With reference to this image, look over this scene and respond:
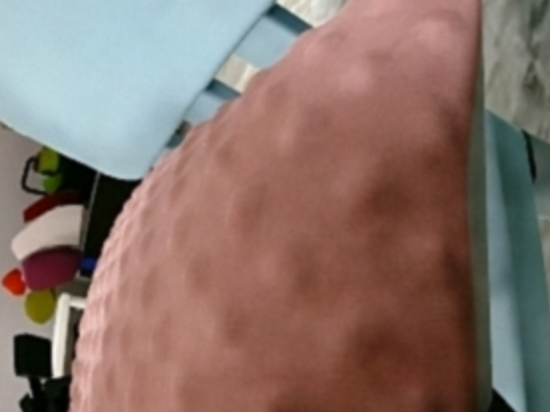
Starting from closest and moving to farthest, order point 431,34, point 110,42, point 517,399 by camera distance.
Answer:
1. point 431,34
2. point 517,399
3. point 110,42

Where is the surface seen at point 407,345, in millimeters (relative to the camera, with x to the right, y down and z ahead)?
(22, 24, 82)

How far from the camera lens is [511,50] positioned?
0.697 meters

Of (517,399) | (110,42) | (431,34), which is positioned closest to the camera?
(431,34)

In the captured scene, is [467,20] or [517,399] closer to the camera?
[467,20]

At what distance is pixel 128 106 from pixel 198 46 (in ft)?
0.356

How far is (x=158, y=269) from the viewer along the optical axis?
134mm

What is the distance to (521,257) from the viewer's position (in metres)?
0.287

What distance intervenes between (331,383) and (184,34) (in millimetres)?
281

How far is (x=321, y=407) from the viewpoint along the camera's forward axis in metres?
0.081

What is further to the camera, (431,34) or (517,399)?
(517,399)

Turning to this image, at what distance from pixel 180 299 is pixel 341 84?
6.1 cm

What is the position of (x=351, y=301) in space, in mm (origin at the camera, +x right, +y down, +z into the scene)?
(13, 17, 86)

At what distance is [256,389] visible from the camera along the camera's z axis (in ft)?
0.287

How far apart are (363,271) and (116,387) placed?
0.097 meters

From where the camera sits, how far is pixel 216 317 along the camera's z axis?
0.323ft

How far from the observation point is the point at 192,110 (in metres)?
0.387

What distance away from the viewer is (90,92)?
39.8cm

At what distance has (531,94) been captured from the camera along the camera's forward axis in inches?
25.28

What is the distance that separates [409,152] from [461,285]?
1.11 inches

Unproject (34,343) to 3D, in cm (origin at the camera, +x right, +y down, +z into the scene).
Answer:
(-25.3, 13.2, 46.5)

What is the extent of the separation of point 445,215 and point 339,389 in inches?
1.51
